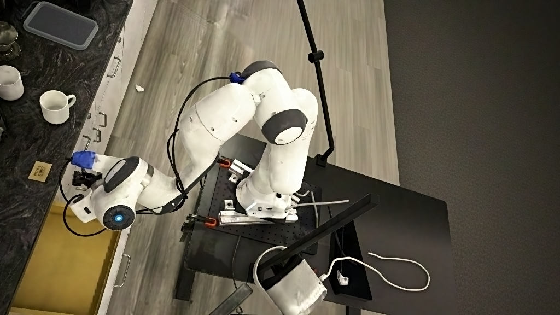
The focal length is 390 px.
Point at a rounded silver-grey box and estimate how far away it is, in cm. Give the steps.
Position in the image: (297, 279)
Opposite edges: (266, 298), (308, 265)
Size in pixels = sqrt((308 - 266)**2 + (298 - 265)**2) = 53 px
Physical size ~ 16.5 cm
Distance = focal length * physical size / size in pixels = 390 * 16.5 / 53 = 121.4 cm
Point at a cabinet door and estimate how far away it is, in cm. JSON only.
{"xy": [132, 48], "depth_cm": 212.5}
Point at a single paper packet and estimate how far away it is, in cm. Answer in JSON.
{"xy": [40, 173], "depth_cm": 121.3}
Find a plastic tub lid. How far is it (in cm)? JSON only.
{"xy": [53, 22], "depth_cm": 146.9}
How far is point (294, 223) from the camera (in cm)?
158.7
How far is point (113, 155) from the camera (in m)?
2.228
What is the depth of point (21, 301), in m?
1.178
